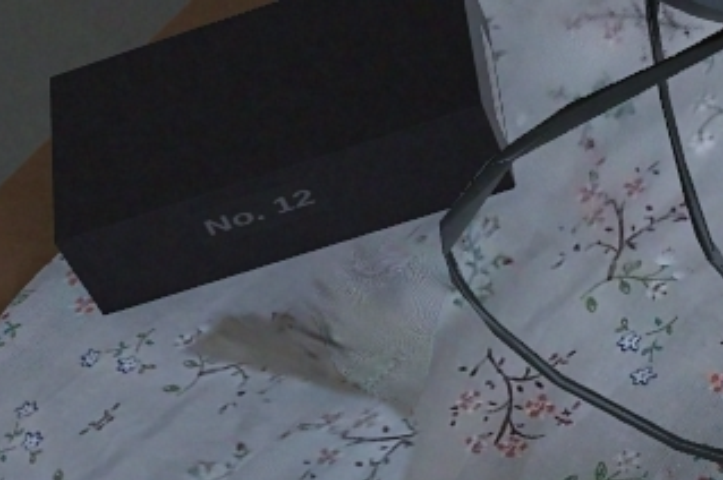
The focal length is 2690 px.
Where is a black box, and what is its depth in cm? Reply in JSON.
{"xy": [193, 164], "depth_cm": 109.7}
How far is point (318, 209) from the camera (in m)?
1.102
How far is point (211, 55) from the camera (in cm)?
113.0
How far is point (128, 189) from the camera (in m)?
1.101
